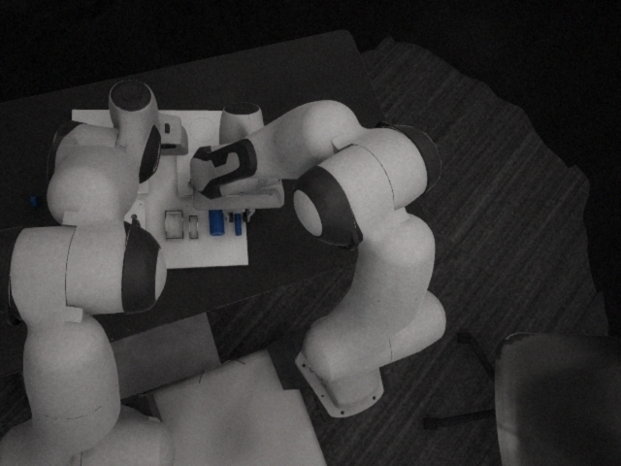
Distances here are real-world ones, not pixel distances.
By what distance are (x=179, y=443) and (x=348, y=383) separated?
72.6cm

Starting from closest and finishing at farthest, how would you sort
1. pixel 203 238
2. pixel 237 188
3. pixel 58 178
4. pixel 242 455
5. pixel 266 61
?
1. pixel 58 178
2. pixel 237 188
3. pixel 203 238
4. pixel 266 61
5. pixel 242 455

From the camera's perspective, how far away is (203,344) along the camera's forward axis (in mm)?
1965

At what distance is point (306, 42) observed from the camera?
1.540m

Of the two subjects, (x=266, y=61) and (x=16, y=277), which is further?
(x=266, y=61)

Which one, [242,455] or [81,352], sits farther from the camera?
[242,455]

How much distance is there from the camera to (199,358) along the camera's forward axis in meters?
1.951

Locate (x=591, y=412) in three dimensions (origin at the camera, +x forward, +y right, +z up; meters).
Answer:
(1.741, 0.825, -0.526)

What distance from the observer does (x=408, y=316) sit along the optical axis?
2.887ft

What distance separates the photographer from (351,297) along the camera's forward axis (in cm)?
91.2

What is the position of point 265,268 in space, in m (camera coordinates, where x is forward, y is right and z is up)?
(1.366, -0.104, -0.082)

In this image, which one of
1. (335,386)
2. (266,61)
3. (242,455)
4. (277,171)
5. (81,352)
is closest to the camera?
(81,352)

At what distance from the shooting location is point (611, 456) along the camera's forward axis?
172.0 cm

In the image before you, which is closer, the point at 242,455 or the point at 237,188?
the point at 237,188

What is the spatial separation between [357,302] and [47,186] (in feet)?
2.661

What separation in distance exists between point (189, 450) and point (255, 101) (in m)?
1.011

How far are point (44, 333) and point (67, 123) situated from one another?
484 millimetres

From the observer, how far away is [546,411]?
1716 mm

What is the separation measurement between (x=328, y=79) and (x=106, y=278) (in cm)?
97.6

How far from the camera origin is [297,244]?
1.395 metres

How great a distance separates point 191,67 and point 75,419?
3.176 feet

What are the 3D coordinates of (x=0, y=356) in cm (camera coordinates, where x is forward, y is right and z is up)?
(121.3, -63.5, -25.3)

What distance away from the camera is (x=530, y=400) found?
1717 mm
